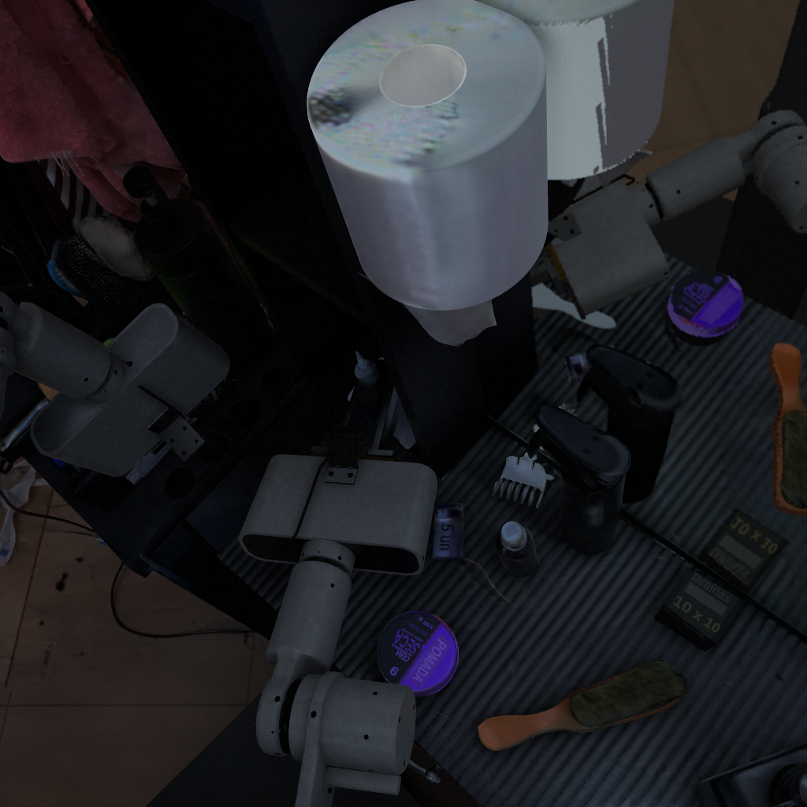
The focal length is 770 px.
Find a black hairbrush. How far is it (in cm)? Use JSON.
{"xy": [94, 281], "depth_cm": 101.1}
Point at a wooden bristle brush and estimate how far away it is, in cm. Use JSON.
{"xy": [647, 696], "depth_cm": 66.5}
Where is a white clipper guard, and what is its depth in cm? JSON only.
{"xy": [521, 474], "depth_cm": 80.3}
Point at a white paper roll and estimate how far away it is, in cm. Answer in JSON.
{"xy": [402, 159], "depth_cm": 32.7}
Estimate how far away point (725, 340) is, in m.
0.431
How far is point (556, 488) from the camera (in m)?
0.798
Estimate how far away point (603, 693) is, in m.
0.671
